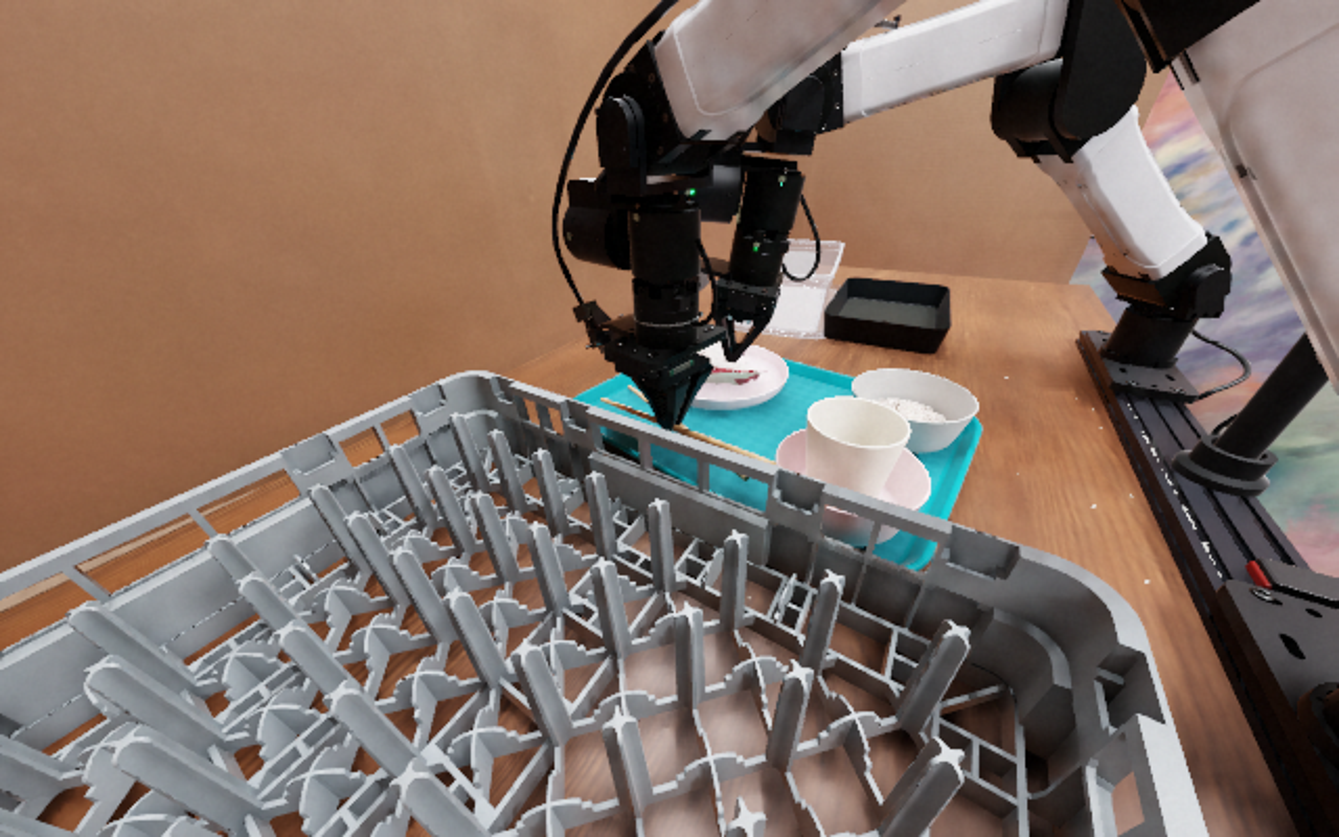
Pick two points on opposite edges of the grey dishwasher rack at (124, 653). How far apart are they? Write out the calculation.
Physical size ≈ 56.3 cm
Edge pixels: (83, 603), (1127, 603)
Size in pixels = 1127 - 83 = 1044 px
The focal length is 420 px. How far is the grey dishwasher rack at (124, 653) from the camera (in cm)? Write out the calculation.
Depth = focal length · physical size / size in pixels = 420 · 56.3 / 1044 = 22.6 cm
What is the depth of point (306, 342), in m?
0.43
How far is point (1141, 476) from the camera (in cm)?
39.0
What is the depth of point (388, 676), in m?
0.27
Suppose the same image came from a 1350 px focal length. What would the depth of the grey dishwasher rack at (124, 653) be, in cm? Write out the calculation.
Depth = focal length · physical size / size in pixels = 1350 · 56.3 / 1044 = 72.8 cm
